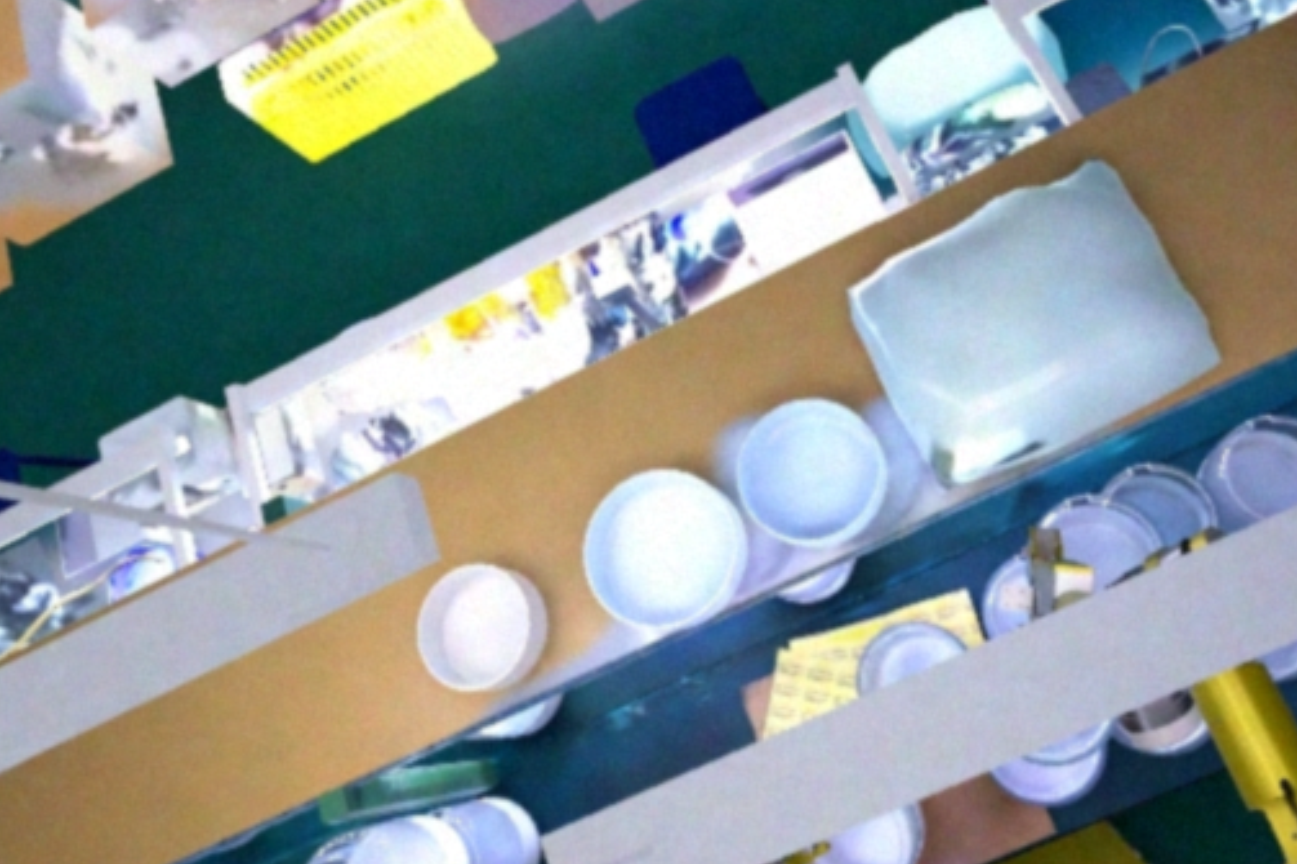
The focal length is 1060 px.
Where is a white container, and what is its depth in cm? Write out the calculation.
Location: (486, 617)
Endpoints: (417, 628), (546, 628)
Apparent size = 546 - 417 = 129 px
Actual size ≈ 17.4 cm
Depth = focal length · actual size / apparent size = 1060 · 17.4 / 129 = 143.0 cm
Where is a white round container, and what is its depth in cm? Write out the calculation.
Location: (687, 558)
Endpoints: (593, 516), (737, 587)
Apparent size = √((737 - 593)² + (587 - 516)²) = 161 px
Actual size ≈ 20.9 cm
Depth = focal length · actual size / apparent size = 1060 · 20.9 / 161 = 137.6 cm
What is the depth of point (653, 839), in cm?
69.5
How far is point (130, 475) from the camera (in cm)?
174.2
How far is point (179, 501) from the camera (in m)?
1.666
